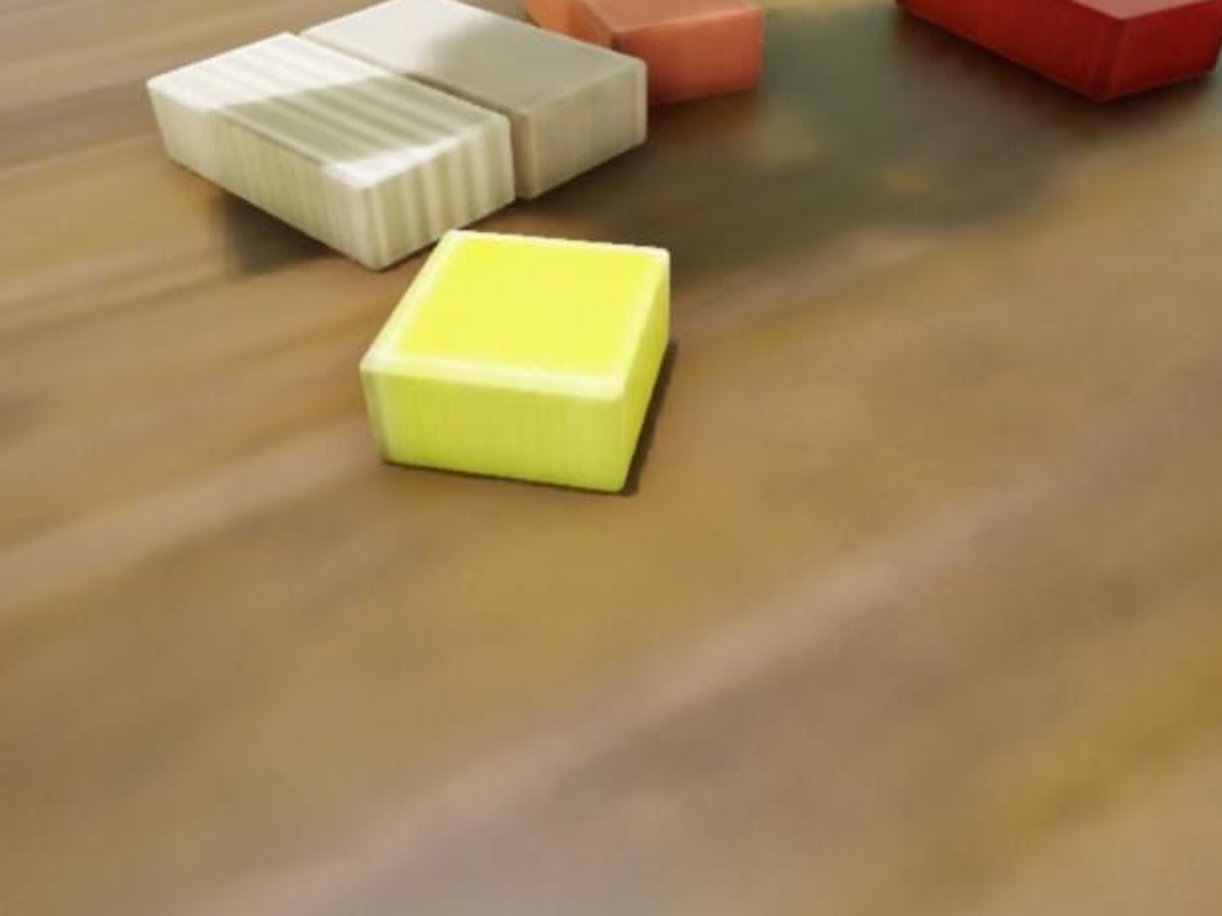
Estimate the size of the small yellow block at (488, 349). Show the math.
Real size ≈ 3.3 cm
Opposite edges: (379, 335), (657, 372)
Apparent size = sqrt((657 - 379)^2 + (372 - 335)^2) = 280 px
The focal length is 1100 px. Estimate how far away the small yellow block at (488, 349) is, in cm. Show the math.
Depth = focal length * real size / apparent size = 1100 * 3.3 / 280 = 13.0 cm
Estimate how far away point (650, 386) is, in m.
0.14
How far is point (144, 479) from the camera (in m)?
0.13
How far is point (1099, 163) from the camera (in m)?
0.18
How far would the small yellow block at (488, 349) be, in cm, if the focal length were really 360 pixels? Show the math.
Depth = focal length * real size / apparent size = 360 * 3.3 / 280 = 4.2 cm
